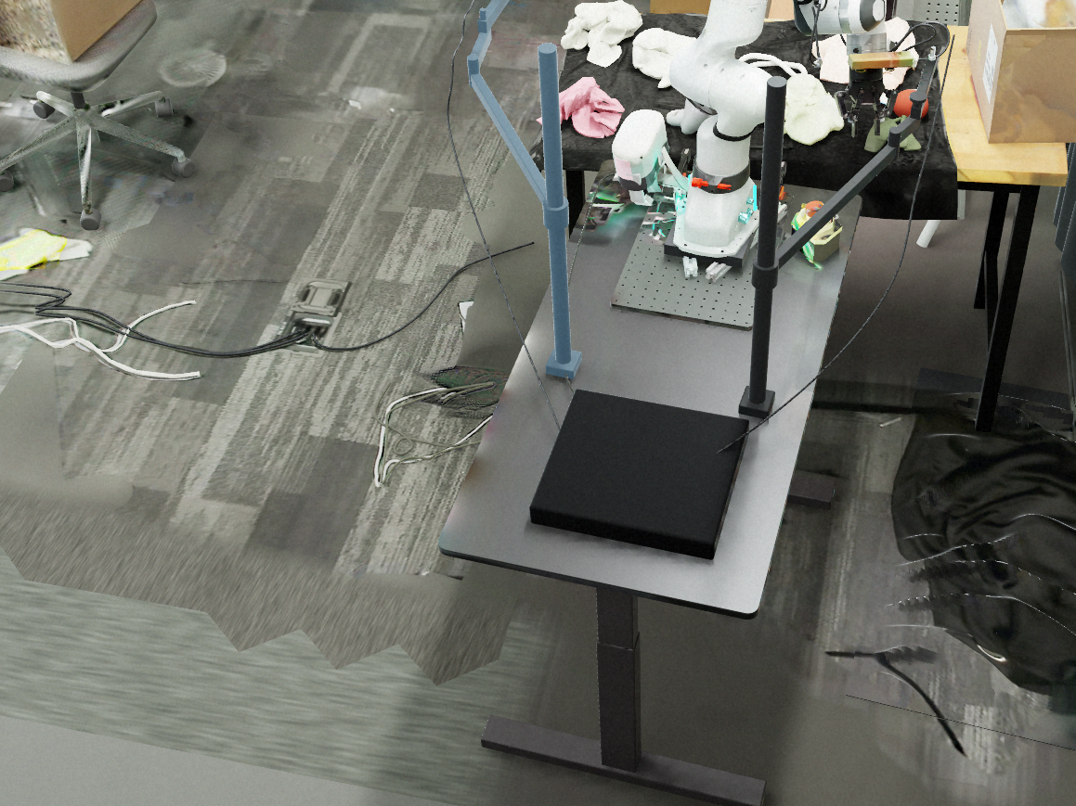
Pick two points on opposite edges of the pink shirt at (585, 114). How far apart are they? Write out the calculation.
True size ≈ 11.7 cm
Edges: (577, 131), (599, 87)
Size in the image = √((599 − 577)² + (131 − 87)²) = 49 px
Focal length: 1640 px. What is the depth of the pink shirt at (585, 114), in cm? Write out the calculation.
Depth = focal length × true size ÷ size in the image = 1640 × 11.7 ÷ 49 = 391.6 cm
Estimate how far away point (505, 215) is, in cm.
515.8
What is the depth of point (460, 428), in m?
4.51
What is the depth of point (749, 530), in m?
3.04
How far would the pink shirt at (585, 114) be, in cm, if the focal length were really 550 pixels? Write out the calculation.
Depth = focal length × true size ÷ size in the image = 550 × 11.7 ÷ 49 = 131.3 cm
